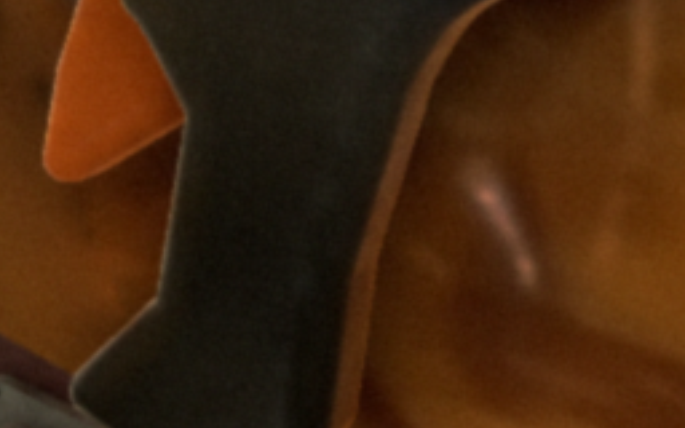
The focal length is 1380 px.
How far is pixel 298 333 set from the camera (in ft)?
0.47

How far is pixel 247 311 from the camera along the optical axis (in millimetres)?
145

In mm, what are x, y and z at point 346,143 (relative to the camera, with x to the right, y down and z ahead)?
(0, -7, 138)

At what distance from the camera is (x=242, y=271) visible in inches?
5.67

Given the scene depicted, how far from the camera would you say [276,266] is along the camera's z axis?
0.14 m

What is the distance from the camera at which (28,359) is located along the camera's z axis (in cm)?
78.8

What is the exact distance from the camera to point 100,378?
15.3cm

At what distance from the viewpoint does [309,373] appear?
14.5 cm

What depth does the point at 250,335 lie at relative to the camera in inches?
5.72

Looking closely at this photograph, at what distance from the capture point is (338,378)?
148 millimetres
